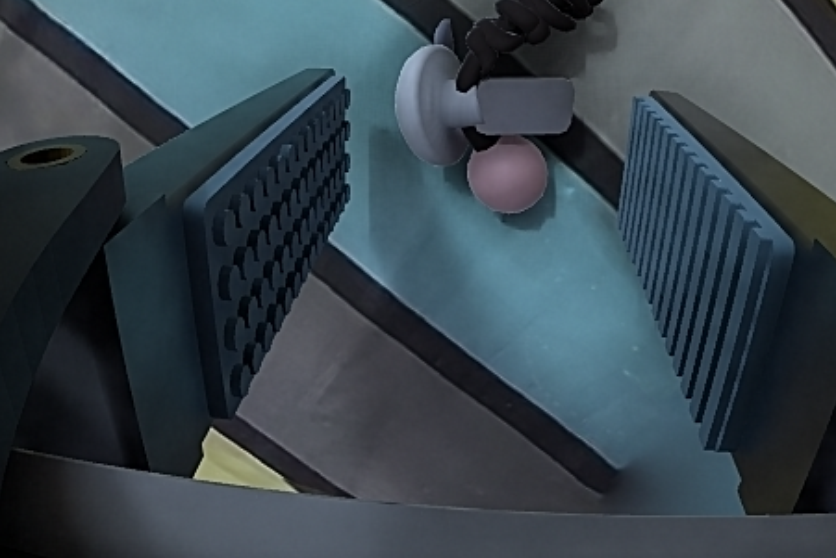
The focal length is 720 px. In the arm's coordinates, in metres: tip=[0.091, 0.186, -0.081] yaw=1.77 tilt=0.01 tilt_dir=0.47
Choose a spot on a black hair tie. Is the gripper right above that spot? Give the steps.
Black hair tie: pixel (445, 110)
Spot straight below the gripper: (488, 133)
Error right in the picture: about -0.007 m
Error up in the picture: about 0.005 m
Picture right, in the arm's axes = (cos(yaw), sin(yaw)) = (cos(1.77), sin(1.77)) = (-0.198, 0.980)
Picture up, in the arm's axes = (-sin(yaw), cos(yaw)) = (-0.980, -0.198)
Move = error right * picture right + error up * picture up = -0.007 * (-0.198, 0.980) + 0.005 * (-0.980, -0.198) = (-0.004, -0.008) m
New position = tip + move = (0.091, 0.186) + (-0.004, -0.008) = (0.087, 0.178) m
Distance to move = sqrt((-0.004)^2 + (-0.008)^2) = 0.009 m
Lined up (within 0.02 m)? 0.009 < 0.02, so yes
